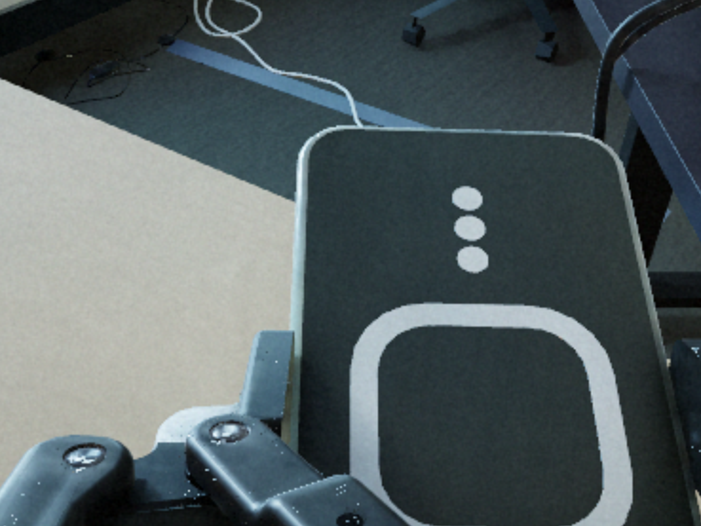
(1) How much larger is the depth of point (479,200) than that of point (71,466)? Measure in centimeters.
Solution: 7.6 cm
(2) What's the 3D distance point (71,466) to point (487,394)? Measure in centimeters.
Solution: 7.9 cm
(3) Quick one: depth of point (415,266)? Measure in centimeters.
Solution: 17.4 cm
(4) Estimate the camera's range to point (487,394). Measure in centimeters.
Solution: 15.8 cm
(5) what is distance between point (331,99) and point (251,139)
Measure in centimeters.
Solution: 25.9 cm
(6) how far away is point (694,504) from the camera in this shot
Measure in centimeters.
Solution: 14.7 cm
